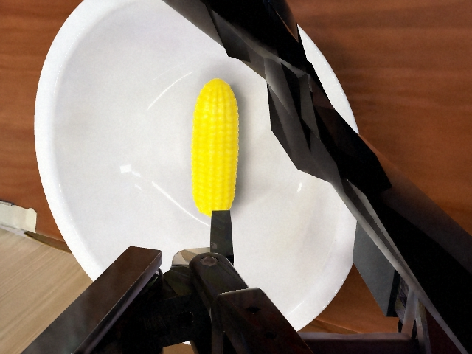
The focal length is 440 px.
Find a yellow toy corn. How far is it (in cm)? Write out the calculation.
Position in the image: (217, 97)
Edges: (191, 147), (238, 147)
Size in pixels = 238 - 191 = 47 px
Actual size ≈ 3.0 cm
Distance = focal length × actual size / size in pixels = 440 × 3.0 / 47 = 28.1 cm
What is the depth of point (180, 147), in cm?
31.2
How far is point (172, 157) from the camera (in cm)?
31.7
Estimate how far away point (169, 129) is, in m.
0.31
